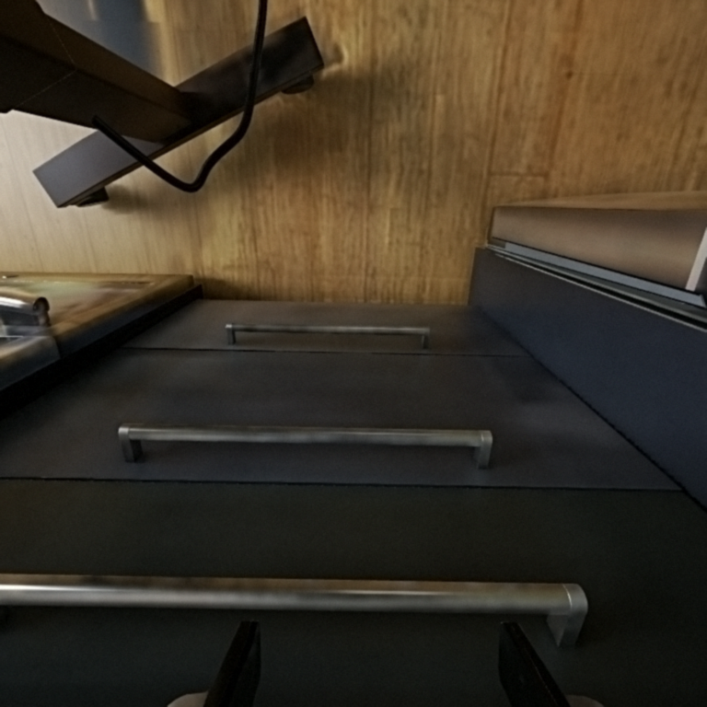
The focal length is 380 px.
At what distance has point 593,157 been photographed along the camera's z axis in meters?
0.85

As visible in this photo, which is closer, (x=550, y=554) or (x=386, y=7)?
(x=550, y=554)

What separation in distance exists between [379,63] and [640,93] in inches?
21.92

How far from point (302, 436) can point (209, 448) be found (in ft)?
0.33

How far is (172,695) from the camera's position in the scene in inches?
7.33

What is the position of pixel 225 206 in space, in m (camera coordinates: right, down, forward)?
(-0.302, -0.345, 0.890)

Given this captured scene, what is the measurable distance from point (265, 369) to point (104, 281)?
52.7 centimetres

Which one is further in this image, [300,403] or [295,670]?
[300,403]

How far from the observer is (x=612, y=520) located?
0.971ft

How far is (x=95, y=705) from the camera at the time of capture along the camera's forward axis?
0.18m

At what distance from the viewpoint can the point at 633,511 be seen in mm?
305

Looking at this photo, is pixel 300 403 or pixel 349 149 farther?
pixel 349 149

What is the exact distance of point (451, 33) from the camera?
767mm

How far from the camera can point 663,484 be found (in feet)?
1.09

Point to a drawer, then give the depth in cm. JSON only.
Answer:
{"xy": [181, 331], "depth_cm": 68.4}

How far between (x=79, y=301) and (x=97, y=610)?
593 mm

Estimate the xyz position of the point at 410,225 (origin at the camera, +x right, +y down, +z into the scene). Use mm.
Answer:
(135, -307, 904)

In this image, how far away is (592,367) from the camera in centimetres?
46.5
